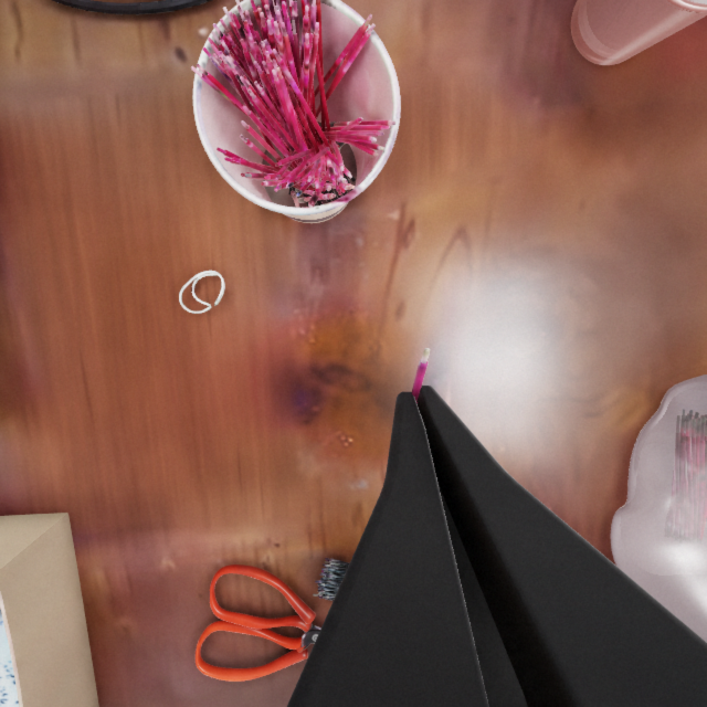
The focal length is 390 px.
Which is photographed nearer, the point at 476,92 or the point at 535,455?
the point at 476,92

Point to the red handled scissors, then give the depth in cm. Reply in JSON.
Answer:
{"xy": [310, 630], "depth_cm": 26.2}

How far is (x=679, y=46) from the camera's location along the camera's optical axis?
0.729 feet

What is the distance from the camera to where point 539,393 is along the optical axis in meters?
0.250

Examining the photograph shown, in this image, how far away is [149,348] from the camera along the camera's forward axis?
235 mm

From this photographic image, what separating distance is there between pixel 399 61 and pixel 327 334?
0.515 ft

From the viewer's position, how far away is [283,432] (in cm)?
24.7

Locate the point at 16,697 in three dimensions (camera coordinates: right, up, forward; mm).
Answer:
(-227, -231, 263)

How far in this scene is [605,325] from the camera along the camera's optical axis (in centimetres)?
24.5

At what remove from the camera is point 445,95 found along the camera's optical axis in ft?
0.724

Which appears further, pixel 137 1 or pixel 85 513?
pixel 85 513

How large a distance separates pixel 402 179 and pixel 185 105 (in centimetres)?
12.7

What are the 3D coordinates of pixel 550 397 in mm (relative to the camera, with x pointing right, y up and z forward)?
(126, -28, 251)

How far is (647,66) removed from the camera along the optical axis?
0.223 metres

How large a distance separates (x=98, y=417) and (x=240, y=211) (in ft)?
0.497

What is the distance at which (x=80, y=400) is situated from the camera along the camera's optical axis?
0.238m

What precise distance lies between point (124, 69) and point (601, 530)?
0.405 meters

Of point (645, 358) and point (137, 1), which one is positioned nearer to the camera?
point (137, 1)
